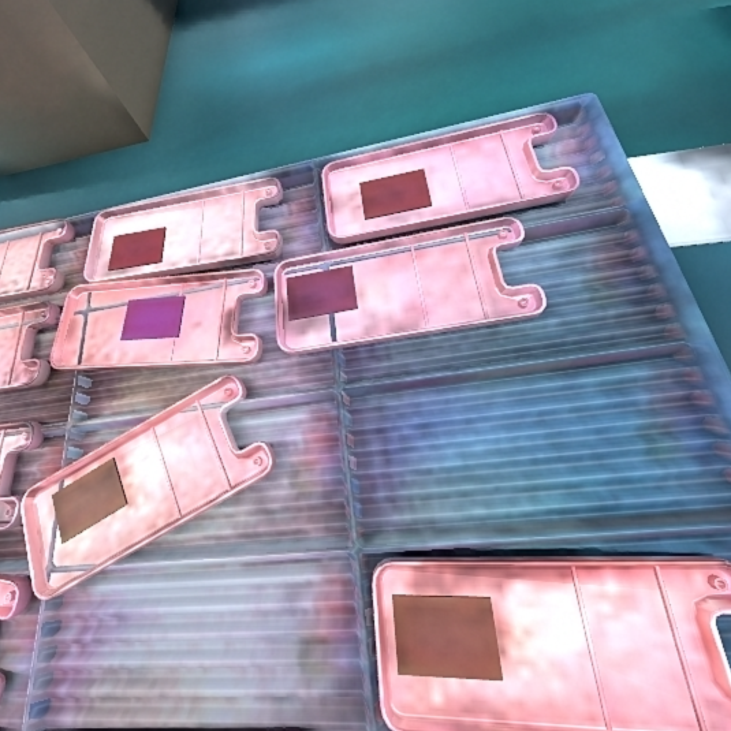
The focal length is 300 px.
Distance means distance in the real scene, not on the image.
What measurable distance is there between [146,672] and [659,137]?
0.308m

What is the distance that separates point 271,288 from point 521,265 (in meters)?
0.106

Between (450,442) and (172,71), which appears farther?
(172,71)

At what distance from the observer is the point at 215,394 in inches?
4.77

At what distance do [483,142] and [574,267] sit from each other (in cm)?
7.0

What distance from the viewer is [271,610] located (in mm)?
102

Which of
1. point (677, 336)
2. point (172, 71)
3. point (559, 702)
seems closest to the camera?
point (559, 702)

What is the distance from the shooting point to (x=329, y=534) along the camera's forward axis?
0.354 feet

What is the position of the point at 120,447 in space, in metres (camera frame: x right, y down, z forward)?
(-0.103, 0.035, 0.118)

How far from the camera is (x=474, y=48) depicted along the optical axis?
0.183 metres

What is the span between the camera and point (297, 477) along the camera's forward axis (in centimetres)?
11.2

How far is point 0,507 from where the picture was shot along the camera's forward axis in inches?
4.55

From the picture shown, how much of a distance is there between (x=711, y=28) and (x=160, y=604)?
0.363m

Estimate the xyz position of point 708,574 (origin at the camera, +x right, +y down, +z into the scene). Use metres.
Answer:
(0.096, 0.060, 0.094)

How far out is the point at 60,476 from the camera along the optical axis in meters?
0.115

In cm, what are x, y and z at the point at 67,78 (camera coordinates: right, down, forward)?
(-16.8, -15.9, 15.7)

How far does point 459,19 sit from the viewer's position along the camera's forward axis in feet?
0.626

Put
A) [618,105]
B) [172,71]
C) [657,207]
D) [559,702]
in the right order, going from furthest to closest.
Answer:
[172,71] > [618,105] > [657,207] > [559,702]

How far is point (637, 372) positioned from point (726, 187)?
94 mm

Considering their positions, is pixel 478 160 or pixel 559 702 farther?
pixel 478 160

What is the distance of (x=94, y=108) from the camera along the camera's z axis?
171mm

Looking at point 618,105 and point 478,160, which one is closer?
point 478,160

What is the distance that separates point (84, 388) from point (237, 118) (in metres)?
0.185
